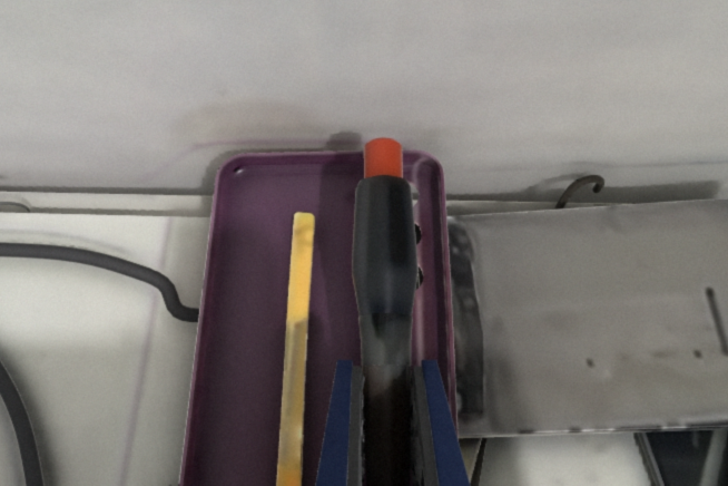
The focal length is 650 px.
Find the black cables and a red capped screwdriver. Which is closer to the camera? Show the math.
Black cables: pixel (86, 254), depth ≈ 21.6 cm
Red capped screwdriver: pixel (375, 226), depth ≈ 16.6 cm
Comparison: 16.6 < 21.6
Answer: red capped screwdriver
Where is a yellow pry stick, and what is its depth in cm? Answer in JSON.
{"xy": [296, 363], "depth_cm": 18.5}
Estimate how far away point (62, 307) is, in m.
0.213
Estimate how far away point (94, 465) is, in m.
0.193
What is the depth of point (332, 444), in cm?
12.7
